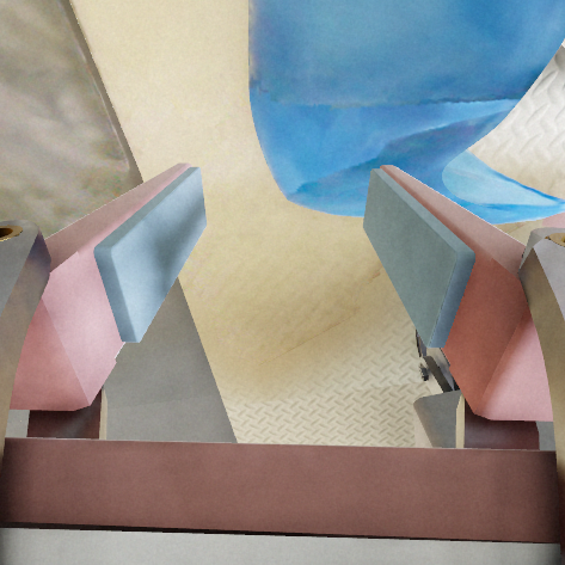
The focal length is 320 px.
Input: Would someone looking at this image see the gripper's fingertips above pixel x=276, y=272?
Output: yep
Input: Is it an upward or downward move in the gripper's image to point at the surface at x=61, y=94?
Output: up
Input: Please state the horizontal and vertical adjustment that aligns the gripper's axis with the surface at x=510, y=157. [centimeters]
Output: right: 27.5, down: 4.5
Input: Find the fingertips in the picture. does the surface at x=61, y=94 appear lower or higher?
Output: higher
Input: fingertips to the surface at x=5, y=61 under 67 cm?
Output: yep
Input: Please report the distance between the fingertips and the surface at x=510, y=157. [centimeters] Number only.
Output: 42.1
